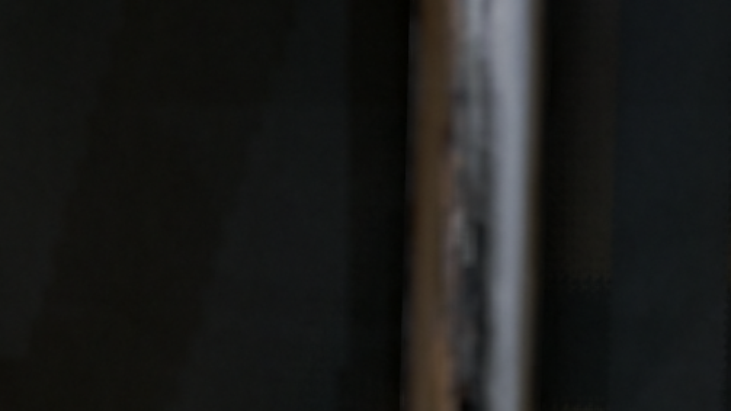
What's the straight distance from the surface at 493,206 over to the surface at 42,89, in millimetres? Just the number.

104

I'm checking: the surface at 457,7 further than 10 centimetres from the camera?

Yep

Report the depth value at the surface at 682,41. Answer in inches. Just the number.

7.8

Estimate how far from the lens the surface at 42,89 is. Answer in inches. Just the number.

10.0

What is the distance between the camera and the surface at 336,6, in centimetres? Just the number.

22.3

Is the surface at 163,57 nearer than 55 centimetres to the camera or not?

Yep

